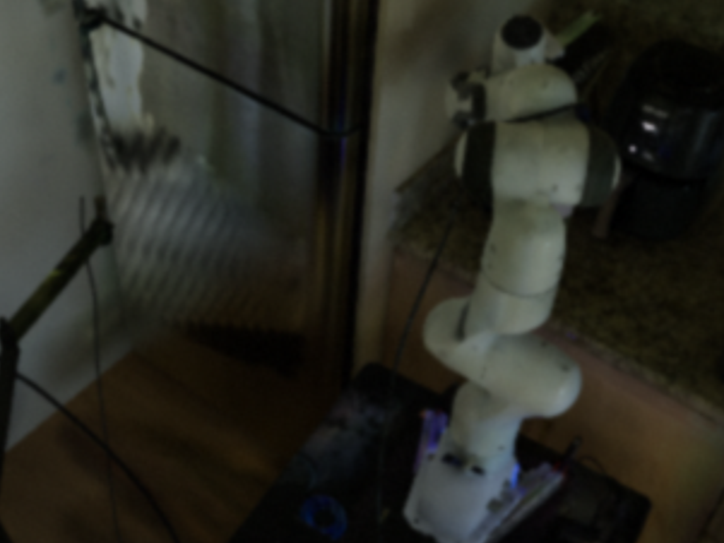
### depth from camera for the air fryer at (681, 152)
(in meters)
2.06

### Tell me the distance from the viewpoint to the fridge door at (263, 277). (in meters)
2.32

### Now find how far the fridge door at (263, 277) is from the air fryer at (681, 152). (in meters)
0.92

